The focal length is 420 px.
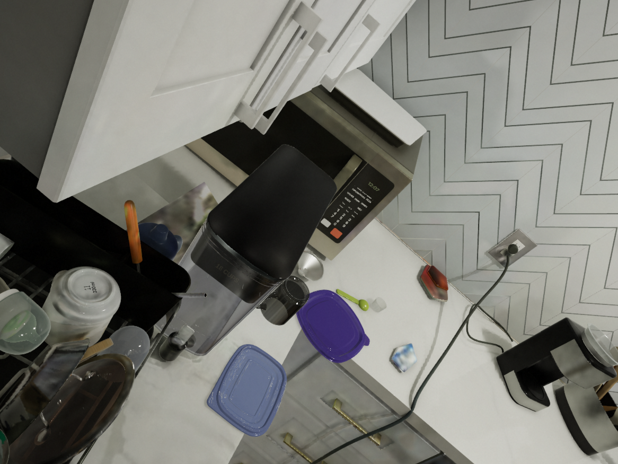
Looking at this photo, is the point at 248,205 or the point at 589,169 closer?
the point at 248,205

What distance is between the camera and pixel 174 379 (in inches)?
26.23

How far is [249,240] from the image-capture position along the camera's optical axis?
0.588 metres

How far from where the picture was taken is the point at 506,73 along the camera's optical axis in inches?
45.49

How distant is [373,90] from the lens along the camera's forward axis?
1163 mm

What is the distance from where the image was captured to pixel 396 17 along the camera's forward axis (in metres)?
1.101

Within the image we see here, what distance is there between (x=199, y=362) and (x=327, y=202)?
14.49 inches

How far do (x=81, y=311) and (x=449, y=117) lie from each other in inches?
43.84

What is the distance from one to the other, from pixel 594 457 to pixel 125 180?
1.581 meters

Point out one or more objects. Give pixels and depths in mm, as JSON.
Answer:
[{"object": "cabinet door", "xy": [171, 43], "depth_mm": 282}, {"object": "dispenser cover", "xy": [295, 204], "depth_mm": 722}, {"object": "shiny metal kitchenware", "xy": [16, 412], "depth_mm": 402}]

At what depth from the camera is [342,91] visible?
3.271 feet

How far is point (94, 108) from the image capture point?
0.861 ft

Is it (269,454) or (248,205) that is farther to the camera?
(269,454)

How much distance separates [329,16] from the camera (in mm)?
568

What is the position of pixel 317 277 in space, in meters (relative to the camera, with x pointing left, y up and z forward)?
(-0.021, -0.113, 1.023)

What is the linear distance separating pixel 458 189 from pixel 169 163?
87.7 centimetres

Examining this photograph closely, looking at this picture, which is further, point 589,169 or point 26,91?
point 589,169

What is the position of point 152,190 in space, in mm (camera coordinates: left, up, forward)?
(345, 92, 914)
